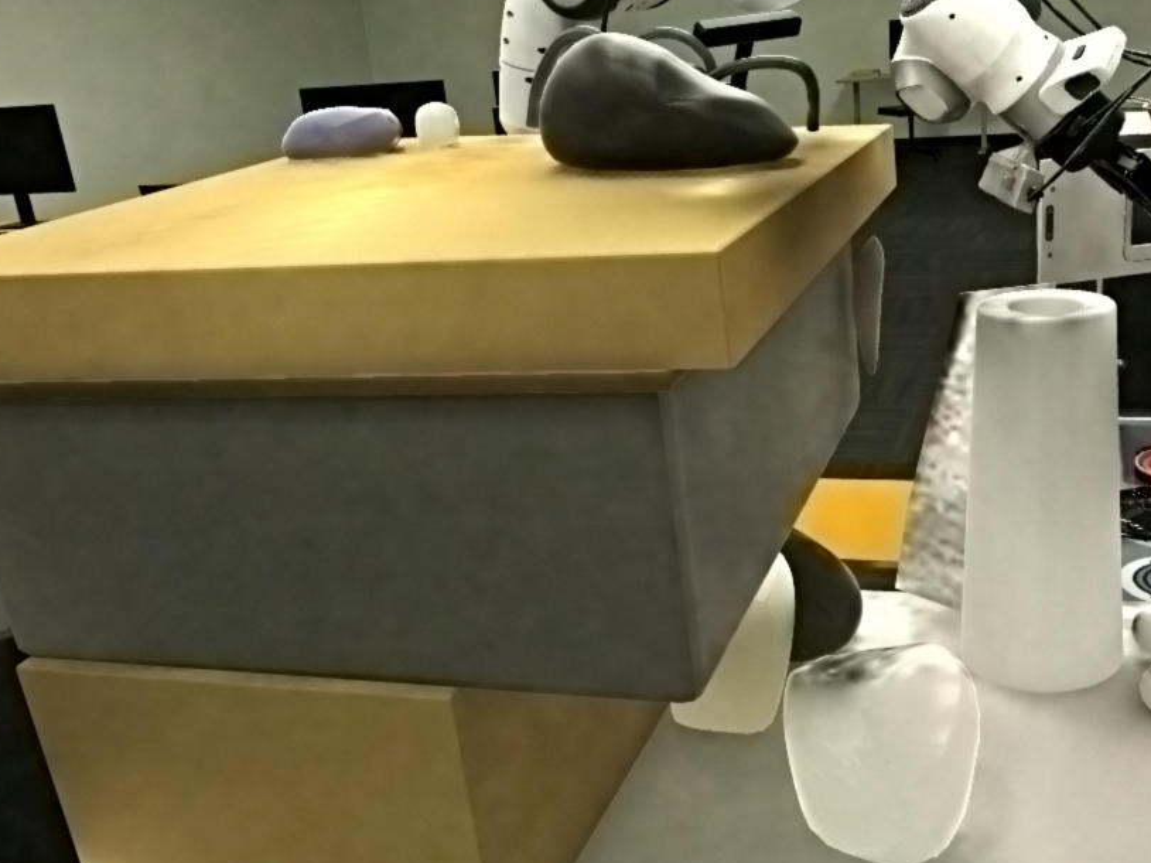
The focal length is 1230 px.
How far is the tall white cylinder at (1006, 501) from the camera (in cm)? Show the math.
True size ≈ 20.3 cm
Edge pixels: (1002, 288), (1010, 688)
Size in the image = √((1010 - 1002)² + (688 - 288)²) = 400 px
Depth = focal length × true size / size in the image = 1230 × 20.3 / 400 = 62.4 cm
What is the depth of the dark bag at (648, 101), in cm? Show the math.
True size ≈ 9.5 cm
Edge pixels: (540, 101), (766, 101)
Size in the image = 766 - 540 = 226 px
Depth = focal length × true size / size in the image = 1230 × 9.5 / 226 = 51.7 cm
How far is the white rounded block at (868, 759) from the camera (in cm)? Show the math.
True size ≈ 8.0 cm
Edge pixels: (792, 770), (978, 745)
Size in the image = √((978 - 792)² + (770 - 745)²) = 188 px
Depth = focal length × true size / size in the image = 1230 × 8.0 / 188 = 52.3 cm
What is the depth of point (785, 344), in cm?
51.2
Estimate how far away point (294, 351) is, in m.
0.39
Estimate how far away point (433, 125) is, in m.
0.65
